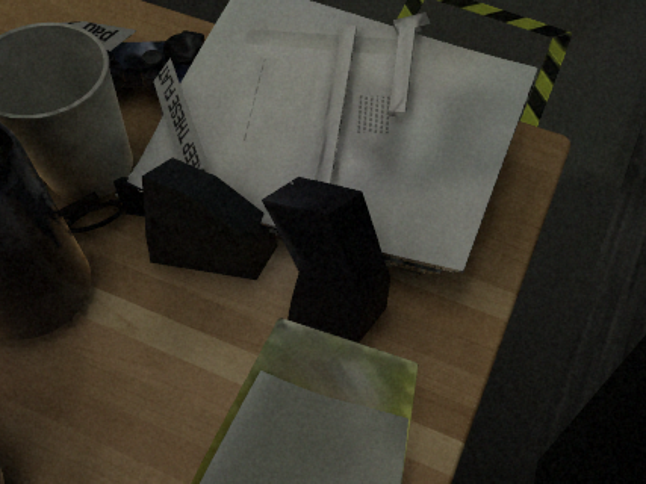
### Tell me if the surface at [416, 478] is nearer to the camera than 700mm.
yes

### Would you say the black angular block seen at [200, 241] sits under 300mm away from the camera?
no

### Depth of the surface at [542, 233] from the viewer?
1870mm

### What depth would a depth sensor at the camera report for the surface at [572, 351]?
1705mm

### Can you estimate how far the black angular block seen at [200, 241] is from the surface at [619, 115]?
1791mm

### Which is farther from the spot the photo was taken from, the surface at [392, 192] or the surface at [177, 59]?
the surface at [177, 59]

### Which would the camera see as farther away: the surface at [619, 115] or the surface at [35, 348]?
the surface at [619, 115]

